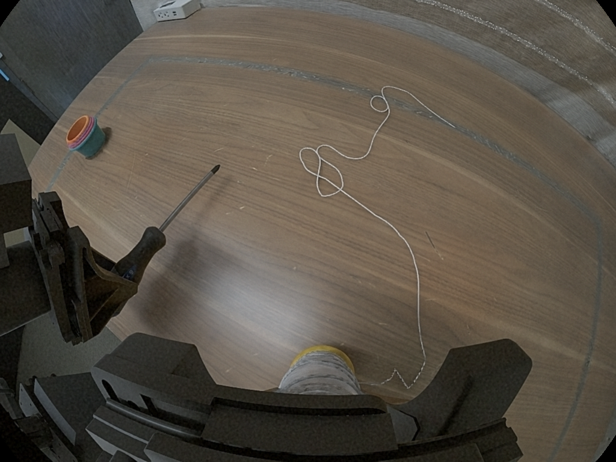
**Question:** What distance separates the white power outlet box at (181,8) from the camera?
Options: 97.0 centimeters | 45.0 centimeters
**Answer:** 45.0 centimeters

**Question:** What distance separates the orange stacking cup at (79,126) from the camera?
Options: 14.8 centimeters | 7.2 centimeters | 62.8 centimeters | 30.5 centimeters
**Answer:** 30.5 centimeters

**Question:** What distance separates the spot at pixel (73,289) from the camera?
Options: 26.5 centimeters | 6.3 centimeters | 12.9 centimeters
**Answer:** 12.9 centimeters

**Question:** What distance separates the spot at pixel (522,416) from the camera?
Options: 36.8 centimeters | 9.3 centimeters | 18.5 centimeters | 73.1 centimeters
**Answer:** 18.5 centimeters

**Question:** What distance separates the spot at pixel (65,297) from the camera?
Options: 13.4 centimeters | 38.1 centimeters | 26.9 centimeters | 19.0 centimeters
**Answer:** 13.4 centimeters

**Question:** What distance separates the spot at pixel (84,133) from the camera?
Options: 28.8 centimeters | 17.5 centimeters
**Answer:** 28.8 centimeters

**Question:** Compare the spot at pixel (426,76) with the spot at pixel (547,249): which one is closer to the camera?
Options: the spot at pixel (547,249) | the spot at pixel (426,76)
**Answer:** the spot at pixel (547,249)

